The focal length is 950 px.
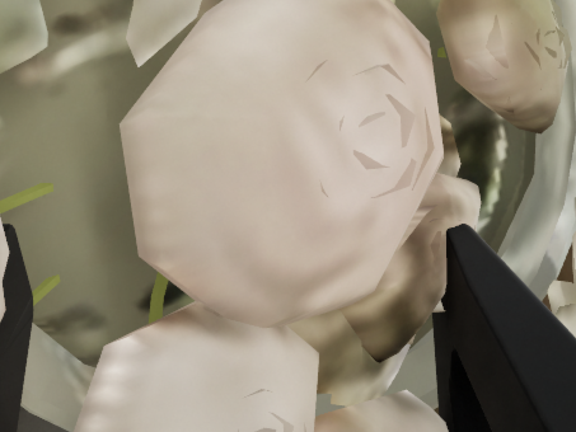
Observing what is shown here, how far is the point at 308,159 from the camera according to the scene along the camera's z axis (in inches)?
3.28

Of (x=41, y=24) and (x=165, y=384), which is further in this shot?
(x=41, y=24)

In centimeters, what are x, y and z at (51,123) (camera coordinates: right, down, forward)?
(-2.9, -1.2, 11.9)

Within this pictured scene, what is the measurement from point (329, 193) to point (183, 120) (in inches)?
0.57

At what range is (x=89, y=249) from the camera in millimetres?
124

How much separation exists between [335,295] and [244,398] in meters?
0.014

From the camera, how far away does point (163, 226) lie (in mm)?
83

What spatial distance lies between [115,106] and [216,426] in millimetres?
50

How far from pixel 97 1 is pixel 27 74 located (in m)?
0.013

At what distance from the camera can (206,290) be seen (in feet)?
0.280

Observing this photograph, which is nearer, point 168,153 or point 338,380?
point 168,153

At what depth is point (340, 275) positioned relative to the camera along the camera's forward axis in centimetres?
8.9

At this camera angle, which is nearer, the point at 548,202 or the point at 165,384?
the point at 165,384

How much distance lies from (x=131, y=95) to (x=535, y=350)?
0.061 m

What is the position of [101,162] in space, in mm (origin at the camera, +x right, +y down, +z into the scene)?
(-24, -7, 120)

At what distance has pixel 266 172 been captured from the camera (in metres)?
0.082

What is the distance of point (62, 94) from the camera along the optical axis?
11.8 centimetres

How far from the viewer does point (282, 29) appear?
86mm

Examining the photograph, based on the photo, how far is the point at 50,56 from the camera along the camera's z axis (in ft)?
0.383

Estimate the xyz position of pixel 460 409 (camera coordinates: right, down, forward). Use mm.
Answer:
(19, 21, 102)
